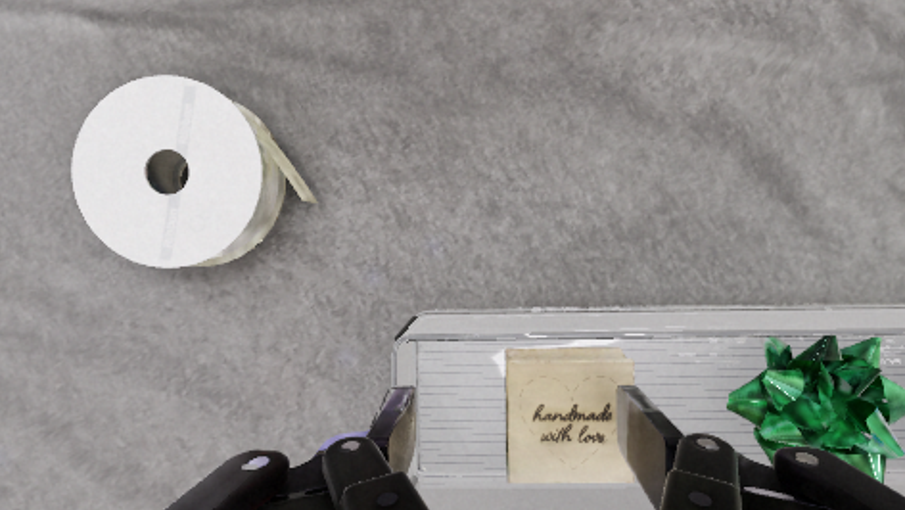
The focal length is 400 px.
How far the fingers are from the white ribbon spool at (231,190) in centimetres? Roughly is fine. Leave out the unit. 15
For the fingers to point straight at pixel (330,190), how much horizontal and vertical travel is needed in centimetres? Roughly is fine. 9 left and 8 up
how to center the jaws on pixel (599,60)? left or right, up or down, how much
(in centimetres) Roughly is fine. 4 right and 15 up
Along the approach axis only, how far from the fingertips to pixel (599,60) in centimetres? Roughly is fine. Leave out the unit. 4
Along the approach direction, how far is pixel (330,190) past the fingertips in centimetres? Roughly is fine. Leave out the unit. 5
